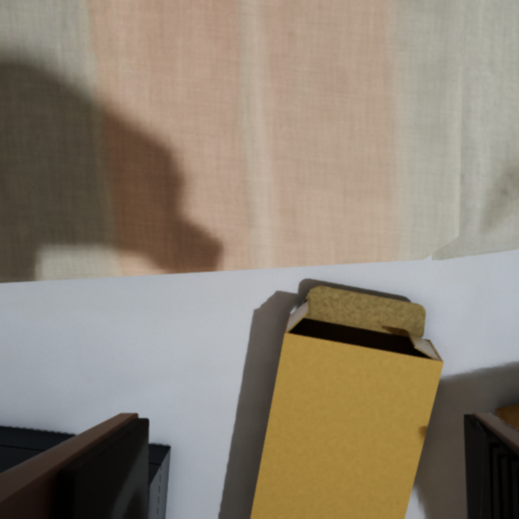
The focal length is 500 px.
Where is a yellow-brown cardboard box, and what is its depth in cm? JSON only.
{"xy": [325, 443], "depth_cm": 31.8}
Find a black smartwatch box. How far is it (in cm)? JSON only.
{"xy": [43, 437], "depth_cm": 35.4}
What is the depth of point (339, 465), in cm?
32.1
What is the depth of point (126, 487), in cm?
10.1
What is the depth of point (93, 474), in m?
0.09
